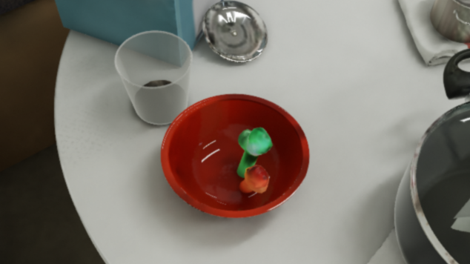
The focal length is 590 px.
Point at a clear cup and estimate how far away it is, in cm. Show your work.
Pixel: (161, 83)
Endpoints: (126, 90), (192, 60)
Span in the image = √((192 − 126)² + (90 − 60)²) = 72 px
Real span ≈ 8.4 cm
Distance from the camera = focal length × real span / span in the image = 590 × 8.4 / 72 = 68.8 cm
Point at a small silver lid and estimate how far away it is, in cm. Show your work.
Pixel: (233, 23)
Endpoints: (210, 6), (259, 55)
Span in the image = √((259 − 210)² + (55 − 6)²) = 69 px
Real span ≈ 9.2 cm
Distance from the camera = focal length × real span / span in the image = 590 × 9.2 / 69 = 78.7 cm
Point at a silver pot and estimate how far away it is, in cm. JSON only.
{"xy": [447, 8], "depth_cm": 79.9}
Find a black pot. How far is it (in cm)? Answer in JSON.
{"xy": [416, 260], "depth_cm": 59.3}
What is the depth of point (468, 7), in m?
0.774
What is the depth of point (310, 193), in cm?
70.0
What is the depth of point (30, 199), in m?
1.493
